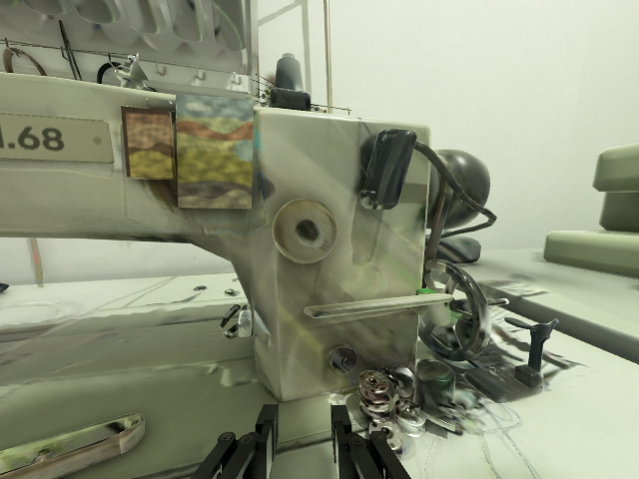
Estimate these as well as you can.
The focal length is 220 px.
Guess how far the metal bobbin at (367, 379) is from the lens.
Answer:
~0.160 m
Report the point-to-point distance between the metal bobbin at (367, 379) and the reverse lever at (423, 302).
Answer:
~0.068 m
Is it the point at (551, 343) or the picture cards at (204, 186) that's closer to the camera?
Answer:
The picture cards at (204, 186)
How far is the reverse lever at (423, 302) from me, looking through this camera?
Answer:
~0.160 m
Compute the depth of the stitch dial at (314, 222) in camera coordinates.
Answer:
~0.141 m
what is distance of the point at (275, 348) to the camera
Answer:
~0.169 m
What's the range from the camera to the point at (213, 396)?
Answer:
~0.172 m
